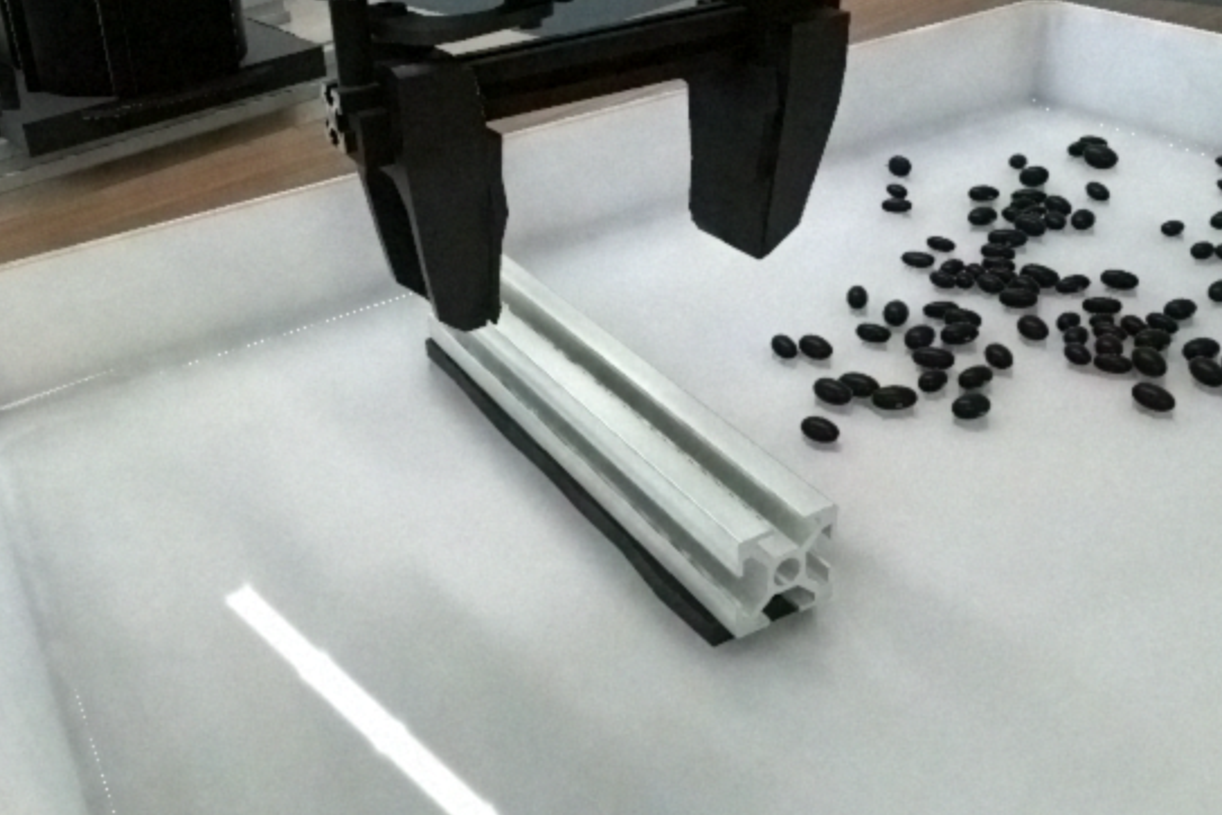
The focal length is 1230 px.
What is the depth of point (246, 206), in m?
0.319
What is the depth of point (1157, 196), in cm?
34.9
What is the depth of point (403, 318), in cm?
32.4
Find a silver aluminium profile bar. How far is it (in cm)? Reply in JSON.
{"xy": [626, 451], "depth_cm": 21.9}
